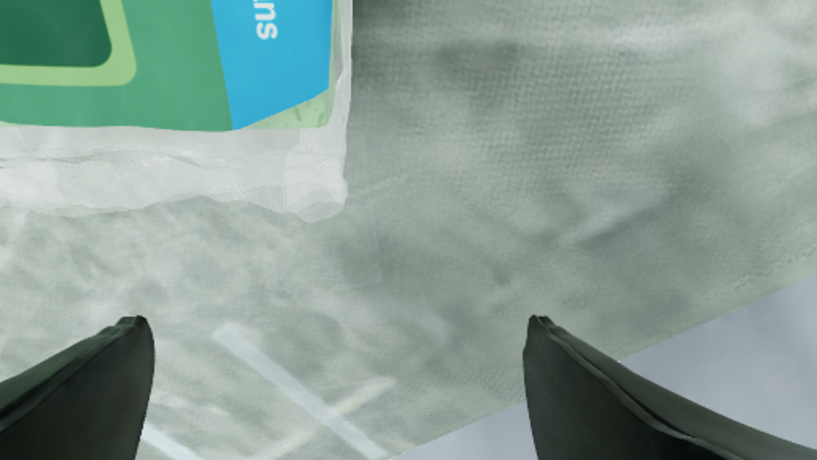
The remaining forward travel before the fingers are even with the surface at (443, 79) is 6.2 cm.
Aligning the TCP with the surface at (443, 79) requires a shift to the right.
